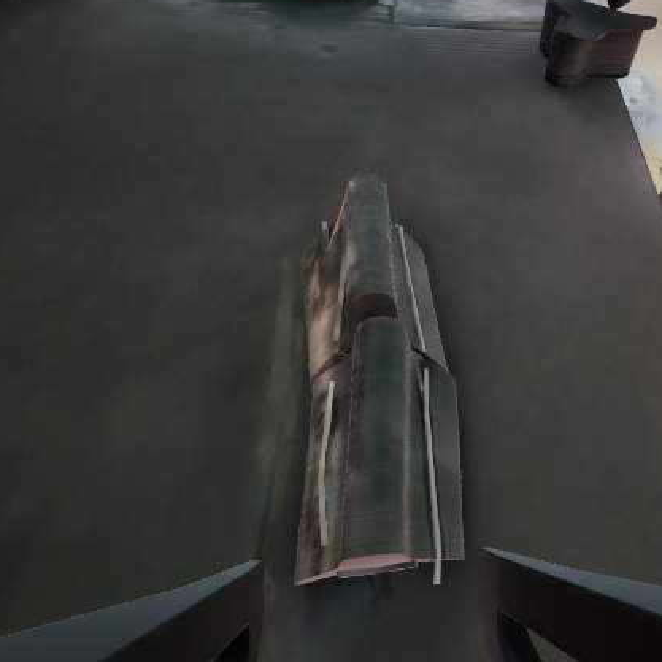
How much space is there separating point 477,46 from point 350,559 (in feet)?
1.51

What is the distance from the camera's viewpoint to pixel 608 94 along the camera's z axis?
392 mm

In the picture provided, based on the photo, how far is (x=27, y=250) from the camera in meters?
0.32

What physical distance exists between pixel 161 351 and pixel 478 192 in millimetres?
235

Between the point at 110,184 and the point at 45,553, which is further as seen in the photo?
the point at 110,184

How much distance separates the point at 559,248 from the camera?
0.30 meters

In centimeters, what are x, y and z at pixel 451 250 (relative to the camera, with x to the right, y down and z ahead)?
(7.8, -5.2, 30.4)

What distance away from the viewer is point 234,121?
38.5cm

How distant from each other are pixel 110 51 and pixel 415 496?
0.48 meters

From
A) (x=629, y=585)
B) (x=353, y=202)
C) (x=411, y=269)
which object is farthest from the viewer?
(x=411, y=269)

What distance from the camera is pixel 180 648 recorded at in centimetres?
6.1

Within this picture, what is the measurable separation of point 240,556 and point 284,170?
0.845 ft

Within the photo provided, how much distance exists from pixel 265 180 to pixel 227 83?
132 millimetres

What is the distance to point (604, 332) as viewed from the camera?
266mm

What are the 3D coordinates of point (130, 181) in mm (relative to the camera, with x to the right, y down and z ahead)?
(-143, -107, 349)

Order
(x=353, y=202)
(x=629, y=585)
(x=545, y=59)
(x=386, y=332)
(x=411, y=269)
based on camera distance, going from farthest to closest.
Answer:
(x=545, y=59), (x=411, y=269), (x=353, y=202), (x=386, y=332), (x=629, y=585)

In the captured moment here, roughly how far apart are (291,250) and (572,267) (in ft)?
0.58

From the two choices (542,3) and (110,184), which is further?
(542,3)

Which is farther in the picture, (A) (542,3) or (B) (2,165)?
(A) (542,3)

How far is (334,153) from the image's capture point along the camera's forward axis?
1.181 feet

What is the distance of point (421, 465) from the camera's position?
197 mm

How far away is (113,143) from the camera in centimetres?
37.4

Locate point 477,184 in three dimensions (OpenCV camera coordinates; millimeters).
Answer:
(104, -104, 336)
